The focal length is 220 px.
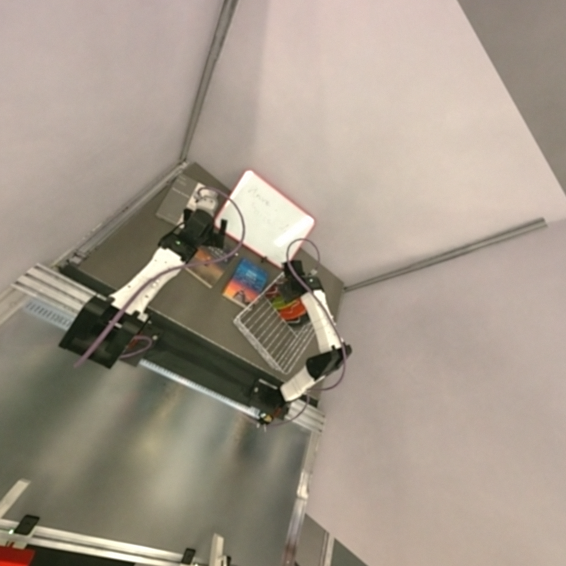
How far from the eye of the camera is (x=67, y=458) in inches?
22.79

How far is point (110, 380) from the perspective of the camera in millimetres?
666

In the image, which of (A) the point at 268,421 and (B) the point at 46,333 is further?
(A) the point at 268,421

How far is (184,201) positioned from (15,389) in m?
0.796

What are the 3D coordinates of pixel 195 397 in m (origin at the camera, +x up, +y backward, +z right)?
(-0.399, -0.786, -0.312)

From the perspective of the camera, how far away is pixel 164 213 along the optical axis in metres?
0.887

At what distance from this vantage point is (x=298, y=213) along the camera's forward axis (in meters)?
1.075

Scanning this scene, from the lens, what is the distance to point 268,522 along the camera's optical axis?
0.816m

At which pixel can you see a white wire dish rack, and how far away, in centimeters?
[236, 319], 86.7 centimeters

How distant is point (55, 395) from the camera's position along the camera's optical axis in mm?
594

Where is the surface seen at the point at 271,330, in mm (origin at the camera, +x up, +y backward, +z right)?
(-217, -1038, -58)

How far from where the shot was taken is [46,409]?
0.578 metres

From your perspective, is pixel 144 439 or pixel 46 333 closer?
pixel 46 333

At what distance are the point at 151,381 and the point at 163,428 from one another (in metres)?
0.151

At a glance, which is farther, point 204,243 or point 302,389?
point 302,389

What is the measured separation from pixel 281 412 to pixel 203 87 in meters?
1.281

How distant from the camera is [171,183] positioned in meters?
0.947

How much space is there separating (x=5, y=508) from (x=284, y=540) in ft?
2.712
